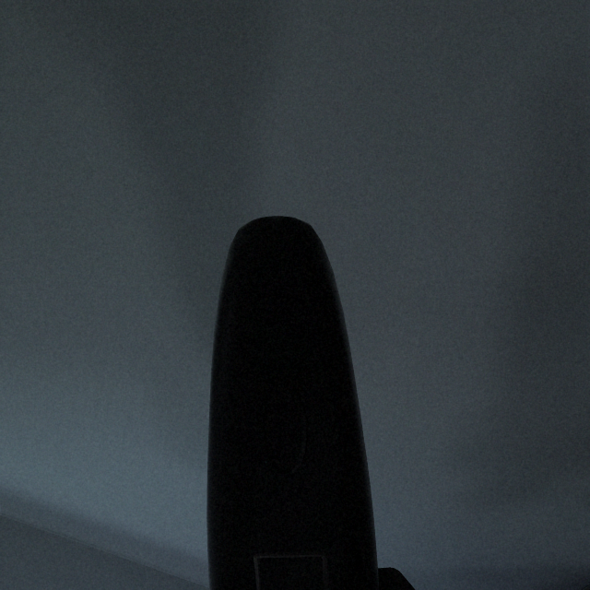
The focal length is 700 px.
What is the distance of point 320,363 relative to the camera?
0.237ft

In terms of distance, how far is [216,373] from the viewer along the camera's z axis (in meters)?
0.074

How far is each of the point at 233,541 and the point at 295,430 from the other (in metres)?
0.018

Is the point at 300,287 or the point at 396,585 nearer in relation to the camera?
the point at 300,287

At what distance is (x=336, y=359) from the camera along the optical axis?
0.073 metres

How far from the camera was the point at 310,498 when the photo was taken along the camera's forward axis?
0.079m

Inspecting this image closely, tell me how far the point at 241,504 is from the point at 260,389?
0.051 feet

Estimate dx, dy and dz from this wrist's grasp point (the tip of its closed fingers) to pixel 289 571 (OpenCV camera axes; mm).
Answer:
(-1, -16, -24)

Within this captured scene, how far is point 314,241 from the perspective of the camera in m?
0.072

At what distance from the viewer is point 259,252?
7.0cm

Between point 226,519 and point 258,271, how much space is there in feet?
0.102

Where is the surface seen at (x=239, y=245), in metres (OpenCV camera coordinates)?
(-0.006, -0.005, 0.071)

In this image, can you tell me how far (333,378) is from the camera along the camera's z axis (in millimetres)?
73

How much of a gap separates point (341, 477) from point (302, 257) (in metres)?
0.026

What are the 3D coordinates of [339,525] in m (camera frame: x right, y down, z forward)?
(0.005, 0.027, 0.081)

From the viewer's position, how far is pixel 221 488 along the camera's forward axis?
0.080 meters

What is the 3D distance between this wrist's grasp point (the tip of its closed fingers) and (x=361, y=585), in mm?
26

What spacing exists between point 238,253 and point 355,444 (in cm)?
2.5

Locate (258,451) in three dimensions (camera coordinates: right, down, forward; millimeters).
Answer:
(-4, 17, 76)

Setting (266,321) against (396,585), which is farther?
(396,585)

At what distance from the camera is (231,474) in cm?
7.8
